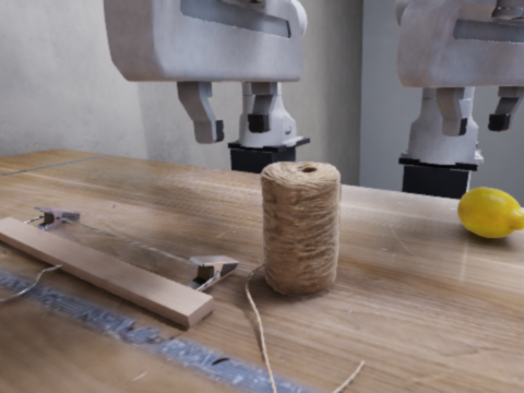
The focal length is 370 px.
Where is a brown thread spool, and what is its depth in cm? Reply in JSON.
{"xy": [297, 271], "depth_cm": 31.0}
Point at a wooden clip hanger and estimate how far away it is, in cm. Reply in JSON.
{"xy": [134, 286], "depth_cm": 31.4}
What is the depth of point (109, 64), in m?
1.158
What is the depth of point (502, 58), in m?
0.343
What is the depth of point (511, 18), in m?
0.325
